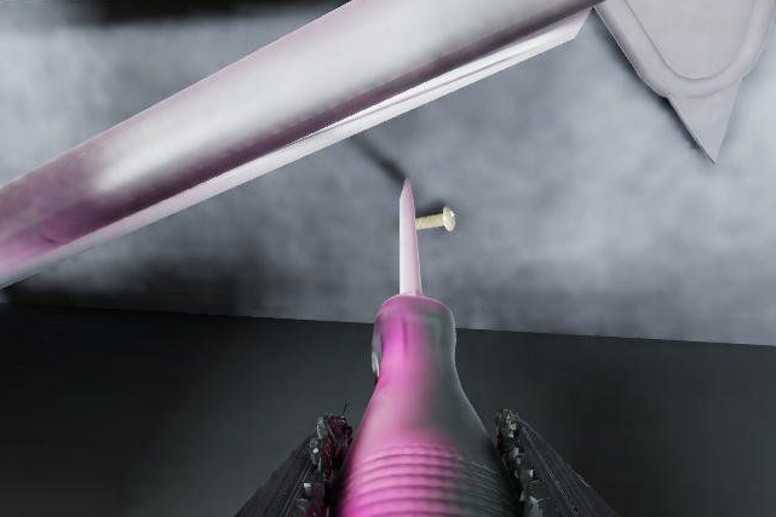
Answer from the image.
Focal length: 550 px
How deep is the screw at (x=448, y=223) relative to the fingertips, in the gripper's pointing direction? Report lengths in cm. Roughly is fine.
Answer: about 17 cm
so is the screw at (x=448, y=223) left of the tool tip or what
(Y/N)
Answer: N
